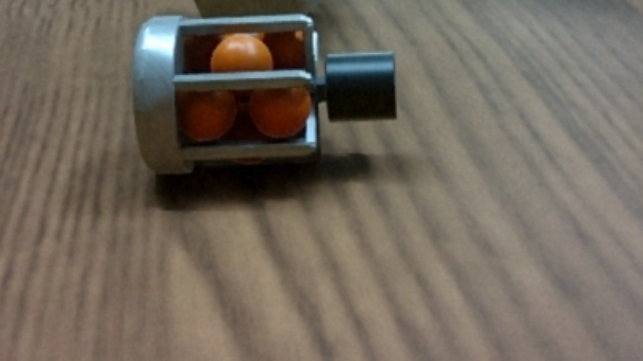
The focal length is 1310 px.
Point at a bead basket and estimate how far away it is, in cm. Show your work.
Pixel: (227, 82)
Edges: (132, 95), (396, 92)
Size in pixels = √((396 - 132)² + (95 - 92)²) = 264 px
Physical size ≈ 4.9 cm
Depth = focal length × physical size / size in pixels = 1310 × 4.9 / 264 = 24.3 cm
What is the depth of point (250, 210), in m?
0.238
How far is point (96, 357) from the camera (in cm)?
19.6
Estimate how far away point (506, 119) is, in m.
0.268
